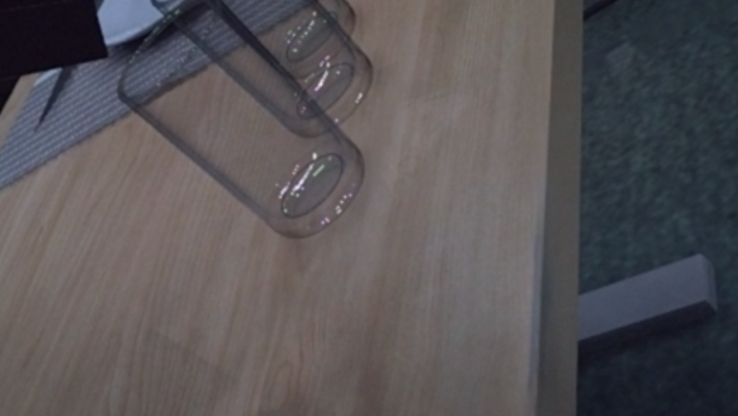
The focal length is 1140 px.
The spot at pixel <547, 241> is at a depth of 17.2 inches.
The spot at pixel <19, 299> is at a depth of 28.7 inches.
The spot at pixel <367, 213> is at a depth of 20.6 inches.
